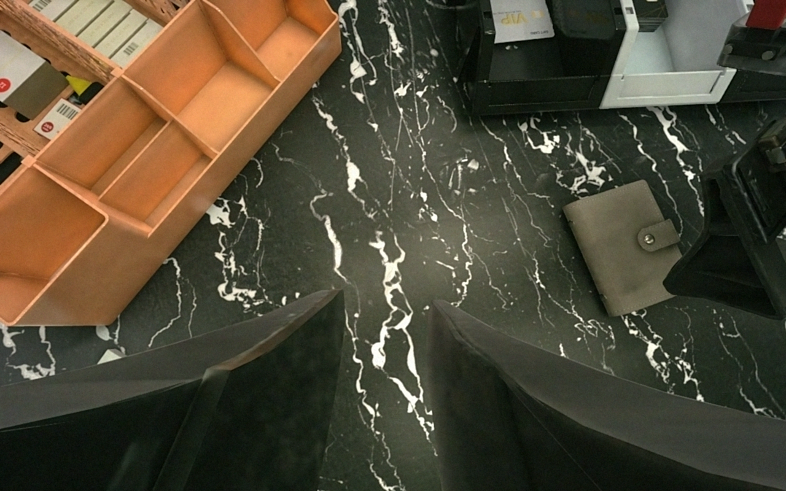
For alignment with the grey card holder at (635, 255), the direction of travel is right.
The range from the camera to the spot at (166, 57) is 28.8 centimeters.
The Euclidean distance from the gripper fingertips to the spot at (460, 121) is 31.6 centimeters.
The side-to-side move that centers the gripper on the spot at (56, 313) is 21.9 centimeters left.
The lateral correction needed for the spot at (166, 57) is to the left.
